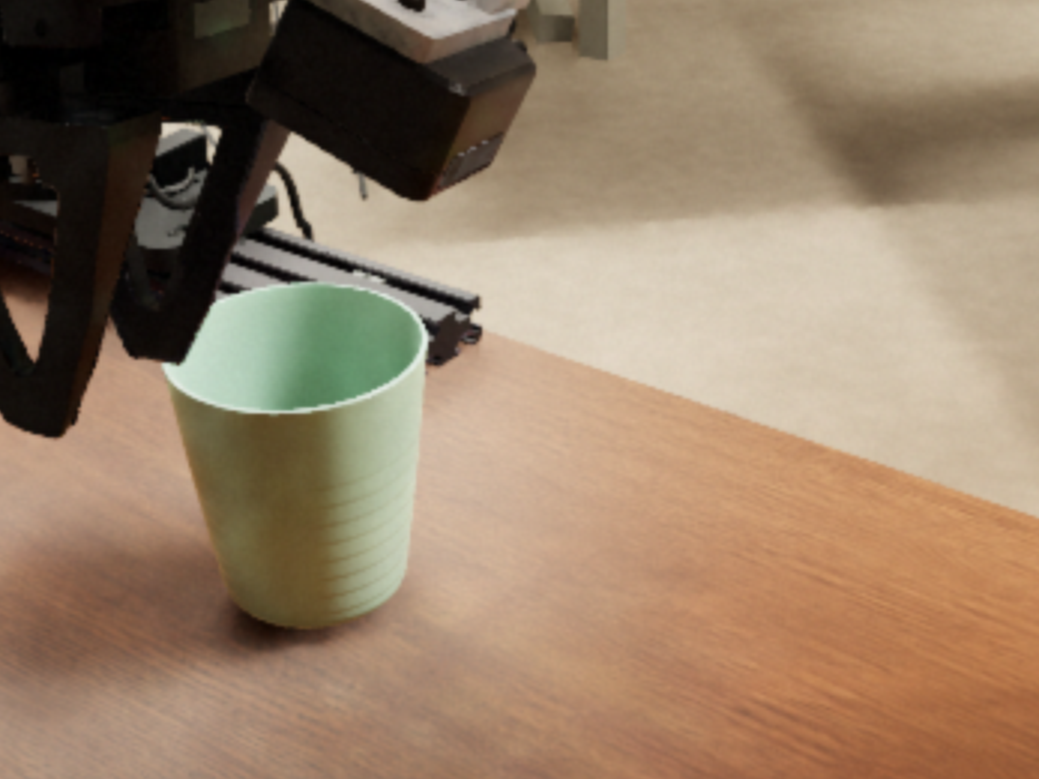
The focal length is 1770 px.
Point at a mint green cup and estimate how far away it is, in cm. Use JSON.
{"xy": [321, 396], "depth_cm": 55.4}
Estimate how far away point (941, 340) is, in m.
2.103
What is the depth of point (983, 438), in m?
1.914
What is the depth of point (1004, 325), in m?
2.121
